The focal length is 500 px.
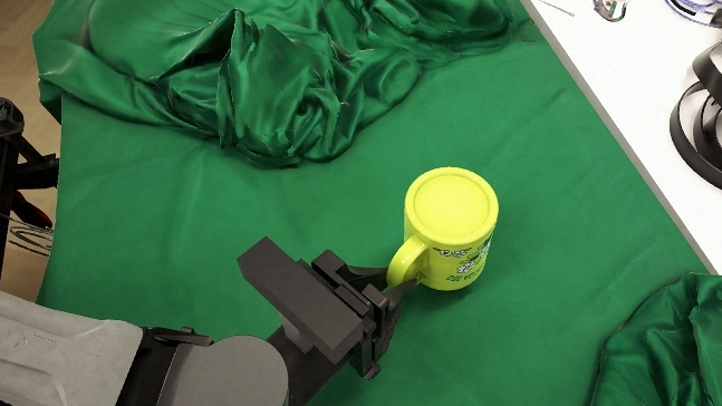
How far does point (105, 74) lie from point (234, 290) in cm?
36.9

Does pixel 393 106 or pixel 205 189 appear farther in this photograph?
pixel 393 106

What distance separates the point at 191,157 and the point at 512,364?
1.494 feet

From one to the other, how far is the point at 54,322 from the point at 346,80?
0.46 meters

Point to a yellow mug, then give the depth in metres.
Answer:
[437, 261], 0.457 metres

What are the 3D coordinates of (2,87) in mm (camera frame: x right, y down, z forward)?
(-1241, -402, 1805)

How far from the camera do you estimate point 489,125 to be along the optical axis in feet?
2.16

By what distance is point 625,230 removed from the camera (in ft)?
1.86

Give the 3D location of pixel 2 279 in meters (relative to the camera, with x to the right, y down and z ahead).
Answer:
(-0.965, 0.205, 1.417)

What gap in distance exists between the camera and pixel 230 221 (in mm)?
607

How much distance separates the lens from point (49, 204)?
1.54 metres

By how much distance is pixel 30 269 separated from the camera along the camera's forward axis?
142.8cm

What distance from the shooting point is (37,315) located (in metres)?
0.30

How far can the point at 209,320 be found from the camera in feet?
1.79

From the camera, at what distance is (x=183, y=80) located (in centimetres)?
63.8

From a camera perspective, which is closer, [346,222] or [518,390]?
[518,390]

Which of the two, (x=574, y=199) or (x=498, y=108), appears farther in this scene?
(x=498, y=108)

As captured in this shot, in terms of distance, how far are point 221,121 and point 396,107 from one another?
230 millimetres
